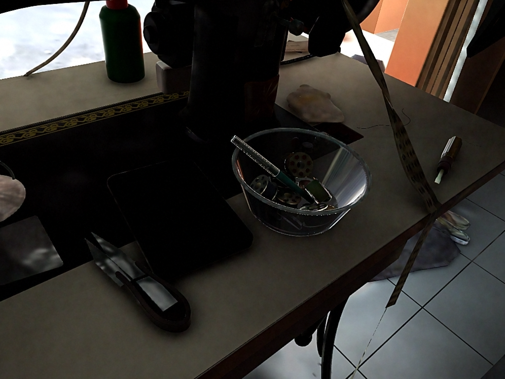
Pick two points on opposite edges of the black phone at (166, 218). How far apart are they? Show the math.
Actual size ≈ 7.1 cm
Edge pixels: (133, 236), (218, 191)
Apparent size = √((218 − 133)² + (236 − 191)²) = 96 px
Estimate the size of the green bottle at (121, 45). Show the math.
Actual size ≈ 7.5 cm
Edge pixels: (119, 9), (125, 83)
Apparent size = √((125 − 119)² + (83 − 9)²) = 74 px
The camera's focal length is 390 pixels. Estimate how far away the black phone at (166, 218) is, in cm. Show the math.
Depth = focal length × actual size ÷ apparent size = 390 × 7.1 ÷ 96 = 28.8 cm
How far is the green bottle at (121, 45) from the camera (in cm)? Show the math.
Depth = focal length × actual size ÷ apparent size = 390 × 7.5 ÷ 74 = 39.5 cm
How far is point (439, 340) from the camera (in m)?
1.064
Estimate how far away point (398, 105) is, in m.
0.456
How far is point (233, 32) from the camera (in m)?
0.305
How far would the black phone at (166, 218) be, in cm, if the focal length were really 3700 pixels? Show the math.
Depth = focal length × actual size ÷ apparent size = 3700 × 7.1 ÷ 96 = 273.6 cm
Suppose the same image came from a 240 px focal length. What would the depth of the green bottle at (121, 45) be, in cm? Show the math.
Depth = focal length × actual size ÷ apparent size = 240 × 7.5 ÷ 74 = 24.3 cm
